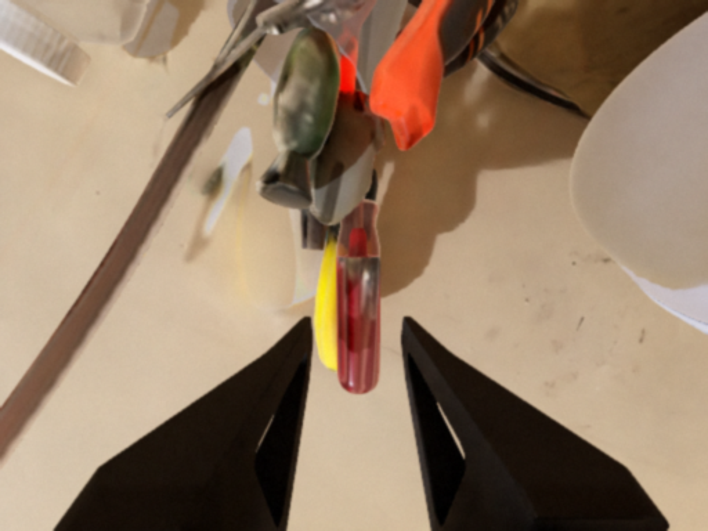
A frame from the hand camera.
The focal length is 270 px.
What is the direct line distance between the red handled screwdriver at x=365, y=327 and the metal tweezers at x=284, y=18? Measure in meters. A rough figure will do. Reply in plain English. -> The Euclidean distance from the red handled screwdriver at x=365, y=327 to the metal tweezers at x=284, y=18 measures 0.11 metres.
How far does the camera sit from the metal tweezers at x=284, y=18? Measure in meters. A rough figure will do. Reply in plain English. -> The camera sees the metal tweezers at x=284, y=18 at a depth of 0.08 metres.
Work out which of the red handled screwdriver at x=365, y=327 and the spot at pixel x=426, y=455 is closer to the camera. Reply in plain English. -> In this photo, of the red handled screwdriver at x=365, y=327 and the spot at pixel x=426, y=455, the one closer to the camera is the spot at pixel x=426, y=455.
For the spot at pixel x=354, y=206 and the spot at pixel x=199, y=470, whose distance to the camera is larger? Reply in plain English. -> For the spot at pixel x=354, y=206 versus the spot at pixel x=199, y=470, the deeper object is the spot at pixel x=354, y=206.
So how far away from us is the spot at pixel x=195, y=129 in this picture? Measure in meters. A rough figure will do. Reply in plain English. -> The spot at pixel x=195, y=129 sits 0.08 metres from the camera.
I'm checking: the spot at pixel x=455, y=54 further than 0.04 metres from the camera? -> yes
